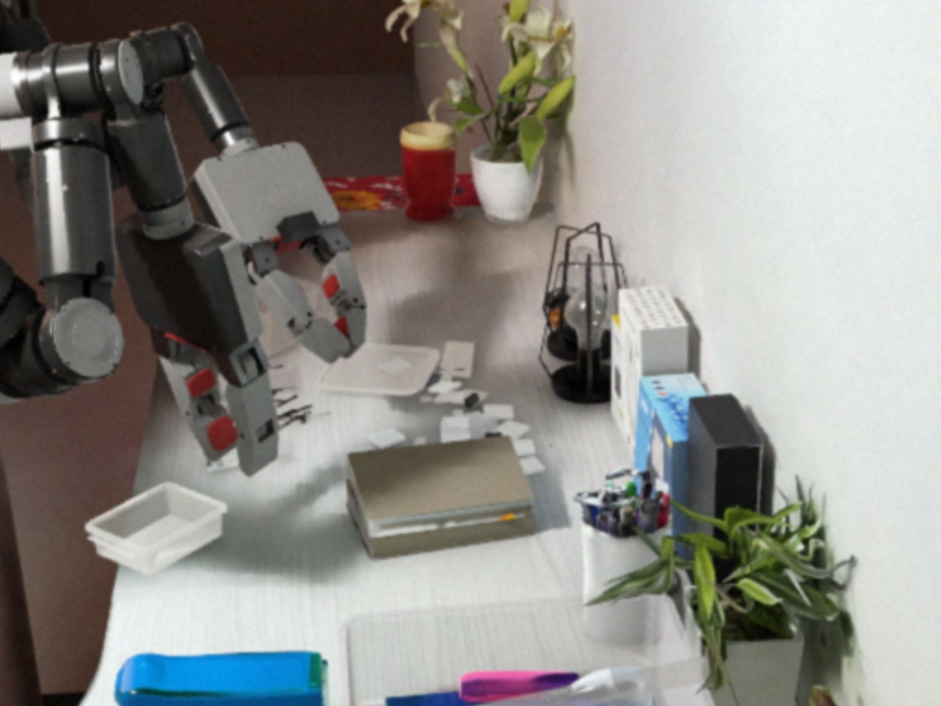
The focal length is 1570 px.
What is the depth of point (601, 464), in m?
1.822
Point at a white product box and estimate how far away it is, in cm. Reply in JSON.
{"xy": [665, 343], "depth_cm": 169.5}
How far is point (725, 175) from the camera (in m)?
1.569
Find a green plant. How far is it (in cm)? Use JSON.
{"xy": [762, 664], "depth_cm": 133.5}
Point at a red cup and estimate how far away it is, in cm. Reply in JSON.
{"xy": [432, 173], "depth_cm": 252.2}
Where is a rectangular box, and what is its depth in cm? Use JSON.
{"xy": [476, 490], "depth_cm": 165.3}
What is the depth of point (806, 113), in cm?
130.3
